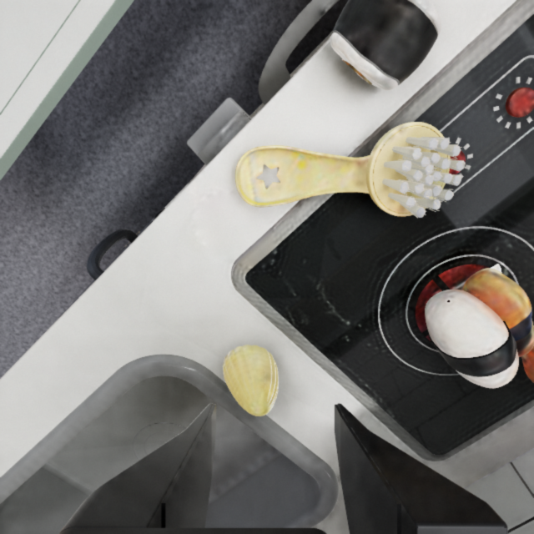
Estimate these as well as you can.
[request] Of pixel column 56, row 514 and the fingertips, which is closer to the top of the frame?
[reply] The fingertips
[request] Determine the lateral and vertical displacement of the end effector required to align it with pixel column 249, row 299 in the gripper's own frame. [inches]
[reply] left by 0.5, up by 1.8
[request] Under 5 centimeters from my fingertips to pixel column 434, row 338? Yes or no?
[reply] No
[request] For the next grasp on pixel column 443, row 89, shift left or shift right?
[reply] right
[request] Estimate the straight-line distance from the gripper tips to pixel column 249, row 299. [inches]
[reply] 2.6
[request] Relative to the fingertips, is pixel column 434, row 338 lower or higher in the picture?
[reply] Higher
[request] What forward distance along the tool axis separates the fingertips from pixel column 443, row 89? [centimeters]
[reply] 0.8
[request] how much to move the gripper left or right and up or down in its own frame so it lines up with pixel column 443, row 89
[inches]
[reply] right by 2.9, up by 5.5
